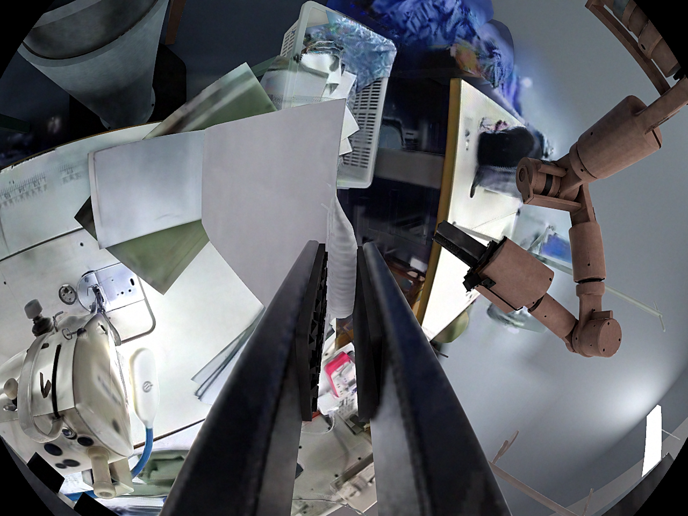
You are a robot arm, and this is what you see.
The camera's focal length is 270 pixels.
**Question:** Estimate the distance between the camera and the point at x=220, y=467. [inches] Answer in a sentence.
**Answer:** Along the camera's viewing axis, the point at x=220, y=467 is 0.7 inches out.

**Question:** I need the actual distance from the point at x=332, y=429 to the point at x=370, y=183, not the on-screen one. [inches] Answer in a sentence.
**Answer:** A straight line from the point at x=332, y=429 to the point at x=370, y=183 would be 30.1 inches long.

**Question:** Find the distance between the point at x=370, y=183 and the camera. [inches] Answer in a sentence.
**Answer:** The photo places the point at x=370, y=183 at a depth of 32.2 inches.

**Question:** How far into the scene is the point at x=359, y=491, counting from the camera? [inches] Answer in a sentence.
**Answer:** Measured from the camera, the point at x=359, y=491 is 18.4 inches away.

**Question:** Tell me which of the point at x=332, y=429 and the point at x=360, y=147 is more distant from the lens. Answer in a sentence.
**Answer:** Of the point at x=332, y=429 and the point at x=360, y=147, the one farther from the camera is the point at x=360, y=147.

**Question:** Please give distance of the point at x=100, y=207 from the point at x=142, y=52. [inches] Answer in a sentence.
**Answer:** The actual distance between the point at x=100, y=207 and the point at x=142, y=52 is close to 7.5 inches.

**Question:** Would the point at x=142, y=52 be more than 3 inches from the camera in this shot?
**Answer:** Yes.

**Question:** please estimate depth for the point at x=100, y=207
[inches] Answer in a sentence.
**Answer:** The estimated depth of the point at x=100, y=207 from the camera is 8.7 inches.

